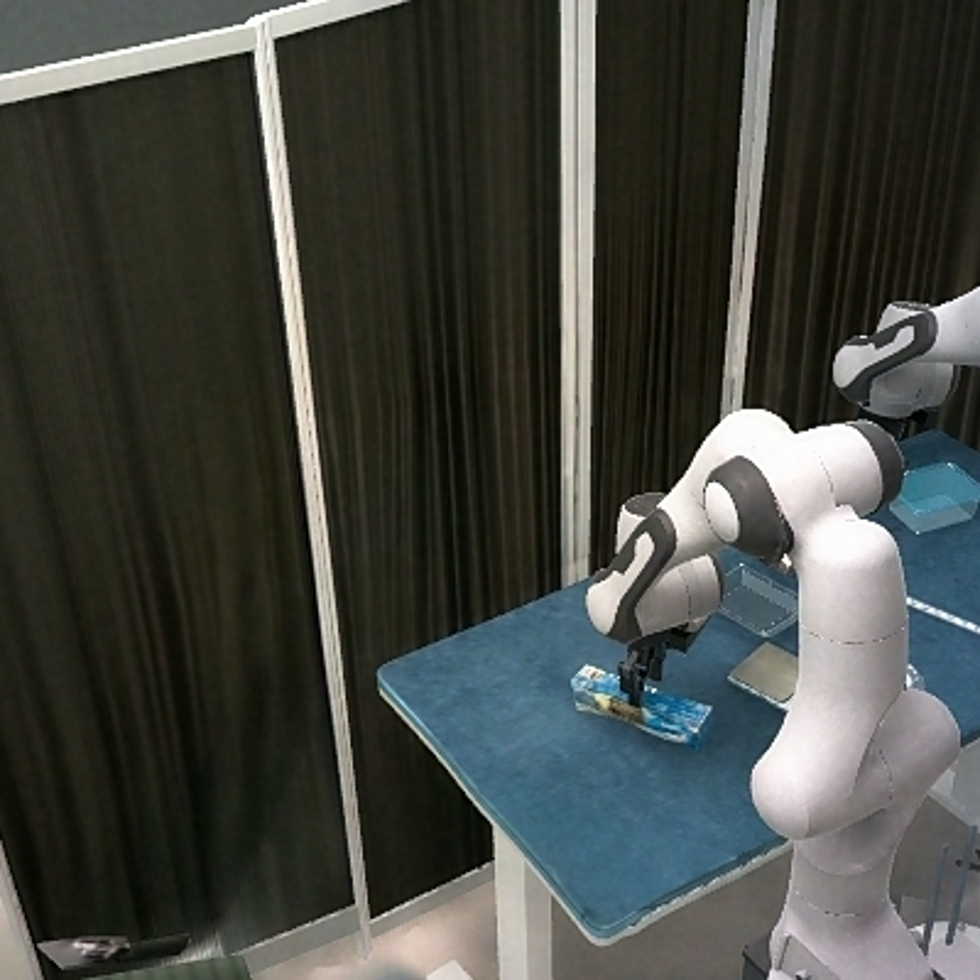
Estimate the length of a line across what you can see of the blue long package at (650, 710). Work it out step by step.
Physical span: about 21.2 cm
Edge pixels: (570, 683), (710, 731)
Span in the image = sqrt((710 - 570)^2 + (731 - 683)^2) = 148 px
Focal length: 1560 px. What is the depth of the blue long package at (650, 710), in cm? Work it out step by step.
Depth = focal length * physical span / span in the image = 1560 * 21.2 / 148 = 223.5 cm
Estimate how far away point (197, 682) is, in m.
2.387
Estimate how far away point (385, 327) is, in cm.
224.1
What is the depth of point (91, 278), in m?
1.976
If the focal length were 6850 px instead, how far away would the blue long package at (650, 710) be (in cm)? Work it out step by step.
Depth = focal length * physical span / span in the image = 6850 * 21.2 / 148 = 981.2 cm
